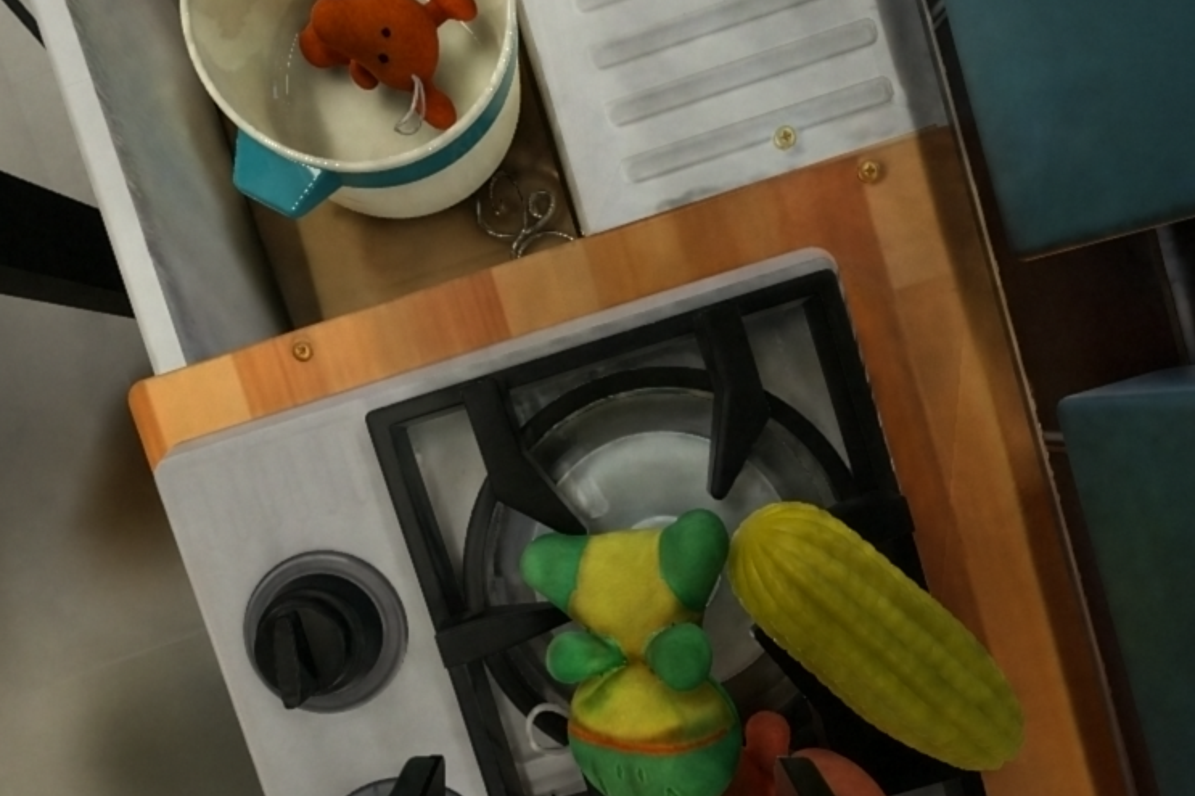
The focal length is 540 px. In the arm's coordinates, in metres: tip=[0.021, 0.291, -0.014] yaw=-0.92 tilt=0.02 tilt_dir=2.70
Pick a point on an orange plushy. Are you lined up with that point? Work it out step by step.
Orange plushy: at (391, 55)
Where the gripper would land: (608, 711)
Gap right in the picture ≈ -0.090 m
Gap up in the picture ≈ 0.227 m
Picture right, in the arm's axes = (cos(yaw), sin(yaw)) = (cos(-0.92), sin(-0.92)) = (0.606, -0.796)
Picture up, in the arm's axes = (-sin(yaw), cos(yaw)) = (0.796, 0.606)
Move = gap right · picture right + gap up · picture up = -0.090 · (0.606, -0.796) + 0.227 · (0.796, 0.606) = (0.126, 0.209) m
New position = tip + move = (0.021, 0.291) + (0.126, 0.209) = (0.147, 0.500) m
Length of the move = √(0.126² + 0.209²) = 0.244 m
Lined up (within 0.02 m)? 0.244 ≥ 0.02, so no
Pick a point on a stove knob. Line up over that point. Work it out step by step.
Stove knob: at (293, 632)
Where the gripper would land: (608, 711)
Gap right in the picture ≈ -0.085 m
Gap up in the picture ≈ 0.020 m
Picture right, in the arm's axes = (cos(yaw), sin(yaw)) = (cos(-0.92), sin(-0.92)) = (0.606, -0.796)
Picture up, in the arm's axes = (-sin(yaw), cos(yaw)) = (0.796, 0.606)
Move = gap right · picture right + gap up · picture up = -0.085 · (0.606, -0.796) + 0.020 · (0.796, 0.606) = (-0.036, 0.080) m
New position = tip + move = (0.021, 0.291) + (-0.036, 0.080) = (-0.015, 0.371) m
Length of the move = √((-0.036)² + 0.080²) = 0.088 m
Already lined up (within 0.02 m)? 0.088 ≥ 0.02, so no
